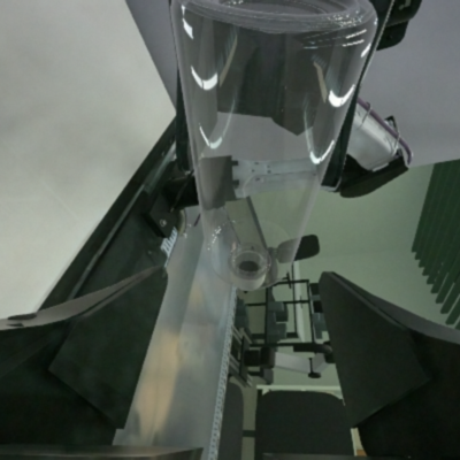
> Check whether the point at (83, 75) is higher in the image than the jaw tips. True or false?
True
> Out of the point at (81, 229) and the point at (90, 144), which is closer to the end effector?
The point at (81, 229)
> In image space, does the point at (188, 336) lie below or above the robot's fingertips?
Below
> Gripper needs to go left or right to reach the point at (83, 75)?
Left
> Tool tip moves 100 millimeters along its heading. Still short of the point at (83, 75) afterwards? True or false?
True
